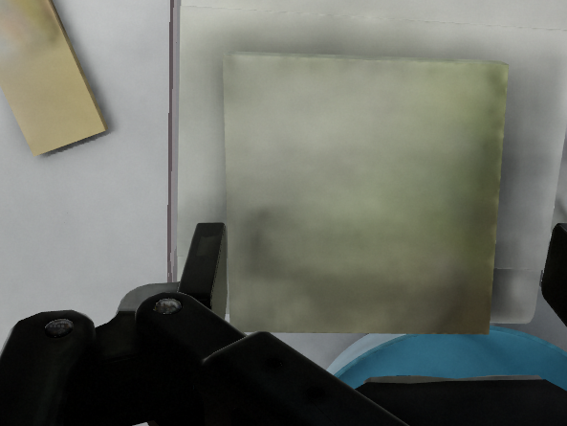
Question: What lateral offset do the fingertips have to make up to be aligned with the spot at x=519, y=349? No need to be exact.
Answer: 10 cm right

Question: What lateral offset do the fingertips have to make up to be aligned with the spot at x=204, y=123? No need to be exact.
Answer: 5 cm left

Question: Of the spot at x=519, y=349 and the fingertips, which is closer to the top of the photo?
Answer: the fingertips

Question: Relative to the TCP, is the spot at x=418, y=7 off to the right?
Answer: yes

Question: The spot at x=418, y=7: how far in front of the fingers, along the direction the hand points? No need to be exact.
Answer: about 3 cm

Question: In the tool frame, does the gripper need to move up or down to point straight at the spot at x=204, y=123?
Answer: up

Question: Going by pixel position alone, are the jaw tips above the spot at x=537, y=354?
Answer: yes

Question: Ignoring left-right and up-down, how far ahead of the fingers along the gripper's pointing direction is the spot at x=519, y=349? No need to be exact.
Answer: about 10 cm

